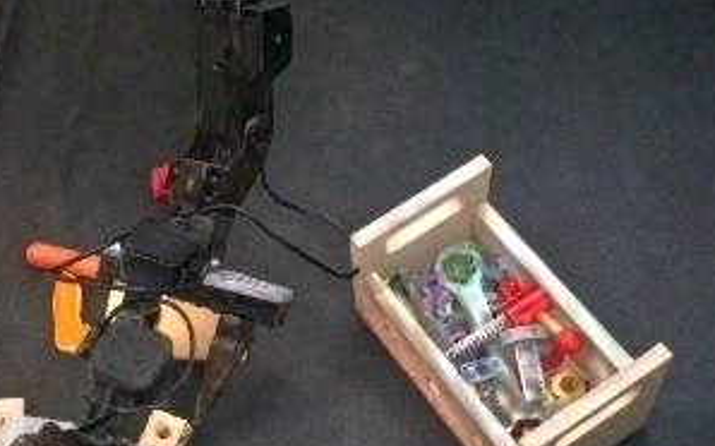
From where this photo was taken, how far away is the grey toy fastener at x=512, y=341 in millimetres?
897 mm
Assess if the wooden toolbox at x=440, y=207 is at a larger distance from the camera than point x=536, y=39.
no
what is distance of point x=675, y=53 to the camera
[millimetres]
1111 mm
Which is the more distant of point x=471, y=221 and point x=13, y=435?
point x=471, y=221
